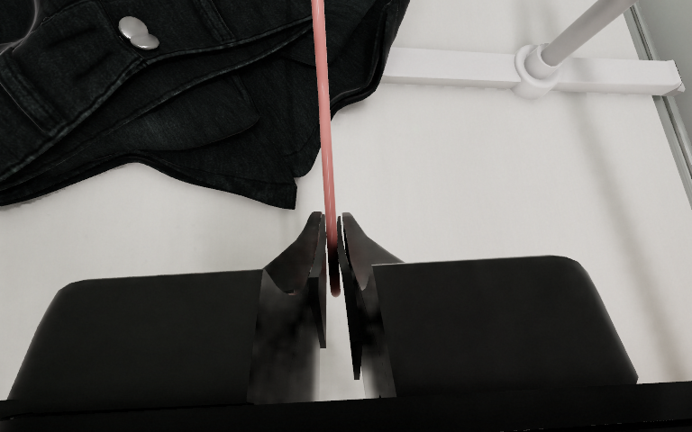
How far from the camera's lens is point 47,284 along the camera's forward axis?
9.26 inches

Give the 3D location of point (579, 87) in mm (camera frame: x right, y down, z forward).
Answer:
(248, -136, 372)

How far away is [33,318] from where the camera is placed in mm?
229

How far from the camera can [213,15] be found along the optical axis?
0.903 ft

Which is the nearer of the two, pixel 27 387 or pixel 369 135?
pixel 27 387

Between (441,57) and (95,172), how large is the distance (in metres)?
0.31

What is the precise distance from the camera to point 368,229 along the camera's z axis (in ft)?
0.96

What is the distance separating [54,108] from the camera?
22.0 cm

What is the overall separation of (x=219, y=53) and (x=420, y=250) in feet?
0.75

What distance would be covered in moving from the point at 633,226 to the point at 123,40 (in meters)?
0.47

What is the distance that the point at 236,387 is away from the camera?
0.090ft

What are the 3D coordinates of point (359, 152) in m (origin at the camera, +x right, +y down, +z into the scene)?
(0.012, -0.056, 0.309)

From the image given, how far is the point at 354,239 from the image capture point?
0.348 ft

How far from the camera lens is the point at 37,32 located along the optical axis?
222 millimetres

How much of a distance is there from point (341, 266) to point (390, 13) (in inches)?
10.16

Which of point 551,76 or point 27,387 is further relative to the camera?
point 551,76

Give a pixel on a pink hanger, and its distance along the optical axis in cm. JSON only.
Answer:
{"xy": [320, 41], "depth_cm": 10.3}

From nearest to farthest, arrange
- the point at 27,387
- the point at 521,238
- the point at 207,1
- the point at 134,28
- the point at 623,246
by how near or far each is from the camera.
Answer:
the point at 27,387 < the point at 134,28 < the point at 207,1 < the point at 521,238 < the point at 623,246
